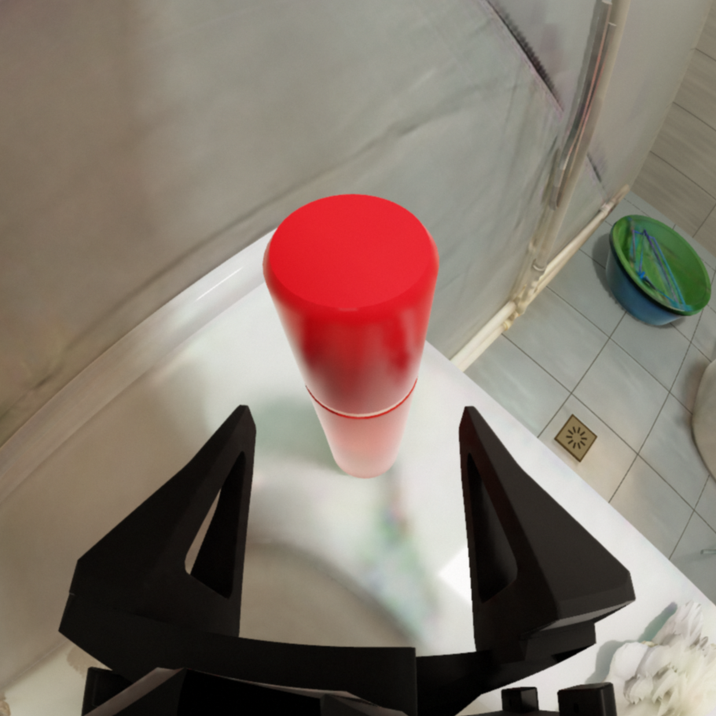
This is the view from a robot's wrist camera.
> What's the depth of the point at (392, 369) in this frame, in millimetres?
Looks like 88 millimetres.
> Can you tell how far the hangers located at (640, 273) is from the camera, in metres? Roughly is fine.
1.14 metres from the camera.
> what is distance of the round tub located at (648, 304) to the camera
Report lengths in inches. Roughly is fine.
44 inches, roughly.
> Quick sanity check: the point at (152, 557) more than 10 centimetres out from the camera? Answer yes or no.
no
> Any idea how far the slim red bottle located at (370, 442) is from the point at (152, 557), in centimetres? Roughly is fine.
Best guess: 8 centimetres.
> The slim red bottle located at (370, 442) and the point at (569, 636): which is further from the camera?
The slim red bottle located at (370, 442) is more distant.
